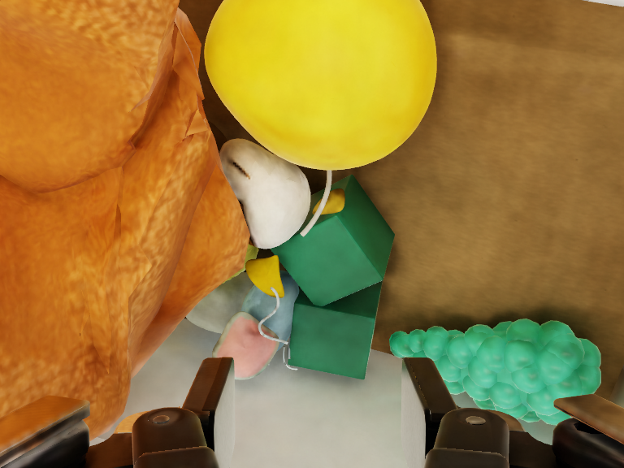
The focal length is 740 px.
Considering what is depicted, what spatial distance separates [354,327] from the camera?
0.877 ft

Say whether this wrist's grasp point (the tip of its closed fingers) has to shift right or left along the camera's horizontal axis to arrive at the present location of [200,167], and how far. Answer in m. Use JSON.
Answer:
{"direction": "left", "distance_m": 0.033}

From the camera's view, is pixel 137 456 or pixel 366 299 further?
pixel 366 299

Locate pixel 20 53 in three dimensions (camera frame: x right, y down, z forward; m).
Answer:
(-0.074, -0.046, 0.189)

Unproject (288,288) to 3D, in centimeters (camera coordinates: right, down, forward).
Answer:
(-0.9, 1.9, 26.6)

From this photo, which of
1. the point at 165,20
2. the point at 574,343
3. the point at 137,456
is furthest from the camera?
the point at 574,343

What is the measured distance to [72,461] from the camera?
12.1 cm

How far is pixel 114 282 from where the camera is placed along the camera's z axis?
0.632 feet

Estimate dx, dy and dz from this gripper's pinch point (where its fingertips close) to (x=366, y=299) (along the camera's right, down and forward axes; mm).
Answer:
(19, -13, 95)

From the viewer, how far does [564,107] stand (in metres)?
0.233

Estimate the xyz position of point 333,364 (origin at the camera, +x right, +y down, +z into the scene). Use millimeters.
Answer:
(8, 49, 277)

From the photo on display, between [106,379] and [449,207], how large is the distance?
0.437ft

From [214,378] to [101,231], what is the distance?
0.193 feet

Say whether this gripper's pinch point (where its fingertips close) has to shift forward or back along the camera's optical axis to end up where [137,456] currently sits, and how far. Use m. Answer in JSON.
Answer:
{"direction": "back", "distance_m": 0.062}

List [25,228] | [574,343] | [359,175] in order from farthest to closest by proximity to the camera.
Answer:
[359,175], [574,343], [25,228]

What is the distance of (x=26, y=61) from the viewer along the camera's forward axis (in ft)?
0.626

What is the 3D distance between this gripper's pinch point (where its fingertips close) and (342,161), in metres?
0.065

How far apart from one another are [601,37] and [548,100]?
24 millimetres

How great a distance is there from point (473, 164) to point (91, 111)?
127 mm

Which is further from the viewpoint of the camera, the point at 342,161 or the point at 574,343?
the point at 574,343

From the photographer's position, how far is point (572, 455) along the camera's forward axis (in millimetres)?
121

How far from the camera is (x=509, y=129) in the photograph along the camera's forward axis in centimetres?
24.0

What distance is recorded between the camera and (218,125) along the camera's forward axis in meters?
0.269

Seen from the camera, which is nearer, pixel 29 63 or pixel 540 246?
pixel 29 63

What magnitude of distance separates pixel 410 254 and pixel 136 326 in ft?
0.372

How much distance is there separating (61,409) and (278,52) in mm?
107

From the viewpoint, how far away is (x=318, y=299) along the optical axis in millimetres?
266
